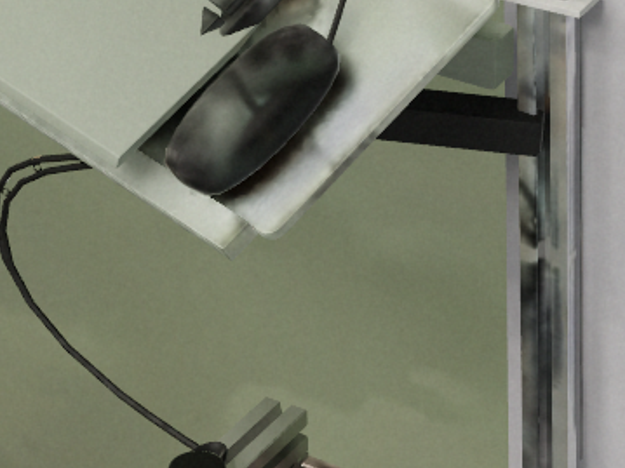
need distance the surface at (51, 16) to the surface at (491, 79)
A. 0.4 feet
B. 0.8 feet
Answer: B. 0.8 feet
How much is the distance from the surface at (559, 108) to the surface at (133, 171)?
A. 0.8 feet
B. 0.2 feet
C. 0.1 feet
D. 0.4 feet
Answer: A. 0.8 feet
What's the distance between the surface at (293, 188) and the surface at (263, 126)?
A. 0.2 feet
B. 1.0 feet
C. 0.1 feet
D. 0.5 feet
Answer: C. 0.1 feet
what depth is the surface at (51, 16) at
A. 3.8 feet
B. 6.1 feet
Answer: B. 6.1 feet
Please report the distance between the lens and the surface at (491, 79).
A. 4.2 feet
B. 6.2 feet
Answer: B. 6.2 feet
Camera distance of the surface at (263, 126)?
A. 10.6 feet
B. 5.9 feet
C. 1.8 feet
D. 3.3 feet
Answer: B. 5.9 feet
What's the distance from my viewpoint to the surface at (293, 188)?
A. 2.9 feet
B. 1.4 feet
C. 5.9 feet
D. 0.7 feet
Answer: C. 5.9 feet
